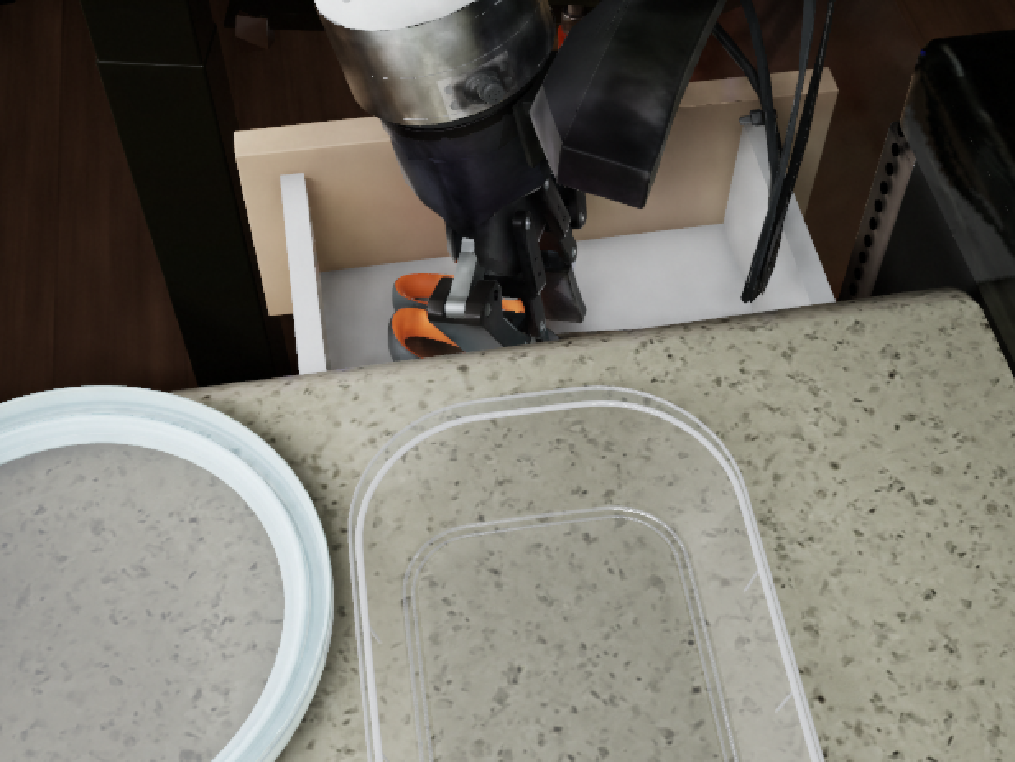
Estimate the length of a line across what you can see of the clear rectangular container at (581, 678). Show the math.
Physical size ≈ 13.3 cm
Edge pixels: (358, 656), (782, 618)
Size in pixels = sqrt((782 - 358)^2 + (656 - 618)^2) = 426 px
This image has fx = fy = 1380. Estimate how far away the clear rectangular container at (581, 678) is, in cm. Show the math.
Distance from the camera = focal length * physical size / size in pixels = 1380 * 13.3 / 426 = 43.1 cm
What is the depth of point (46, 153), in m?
1.832
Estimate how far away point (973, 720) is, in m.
0.473
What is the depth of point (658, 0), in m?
0.553
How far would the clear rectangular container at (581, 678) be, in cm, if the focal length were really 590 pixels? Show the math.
Distance from the camera = focal length * physical size / size in pixels = 590 * 13.3 / 426 = 18.4 cm
